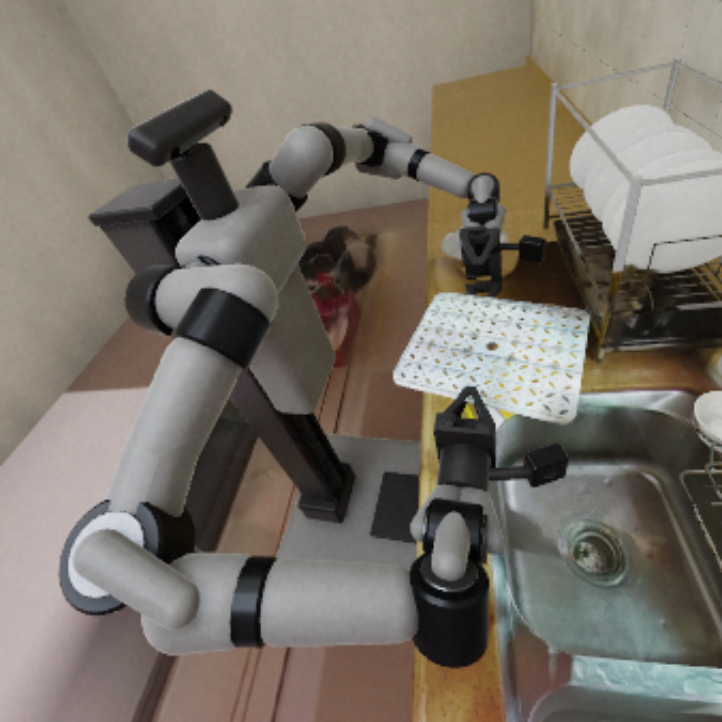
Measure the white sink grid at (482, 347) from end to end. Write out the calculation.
Physical size ≈ 24.4 cm
Opposite edges: (414, 332), (582, 369)
Apparent size = √((582 − 414)² + (369 − 332)²) = 172 px
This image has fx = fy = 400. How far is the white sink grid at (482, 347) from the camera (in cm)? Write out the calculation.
Depth = focal length × physical size ÷ apparent size = 400 × 24.4 ÷ 172 = 56.7 cm
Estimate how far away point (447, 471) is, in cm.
43.0
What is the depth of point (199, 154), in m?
0.524
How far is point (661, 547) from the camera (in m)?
0.684
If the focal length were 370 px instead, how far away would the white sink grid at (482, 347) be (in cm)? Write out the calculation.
Depth = focal length × physical size ÷ apparent size = 370 × 24.4 ÷ 172 = 52.5 cm
